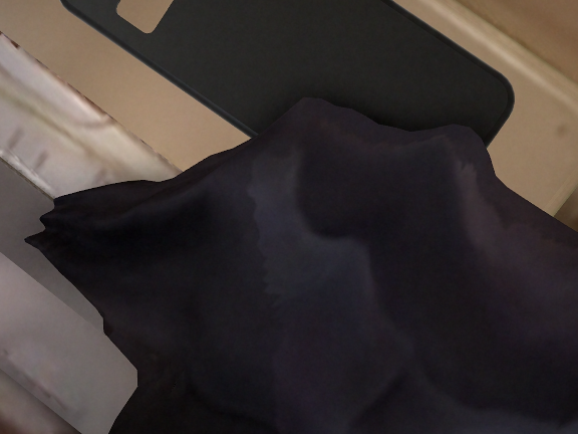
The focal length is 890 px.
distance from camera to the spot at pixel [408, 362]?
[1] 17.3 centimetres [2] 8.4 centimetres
[1]
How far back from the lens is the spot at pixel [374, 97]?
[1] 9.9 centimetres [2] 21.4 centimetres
[2]
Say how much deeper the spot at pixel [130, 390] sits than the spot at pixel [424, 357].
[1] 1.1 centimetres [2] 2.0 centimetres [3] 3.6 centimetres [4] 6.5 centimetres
[4]
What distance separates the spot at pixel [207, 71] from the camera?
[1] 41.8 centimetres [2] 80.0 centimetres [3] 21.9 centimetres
[3]
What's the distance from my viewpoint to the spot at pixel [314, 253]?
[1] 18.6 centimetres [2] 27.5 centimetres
[1]
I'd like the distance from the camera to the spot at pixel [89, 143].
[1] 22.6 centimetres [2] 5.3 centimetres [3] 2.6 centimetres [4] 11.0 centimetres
[1]
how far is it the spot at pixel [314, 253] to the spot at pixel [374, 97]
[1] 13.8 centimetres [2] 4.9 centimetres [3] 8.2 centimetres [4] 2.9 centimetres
[2]
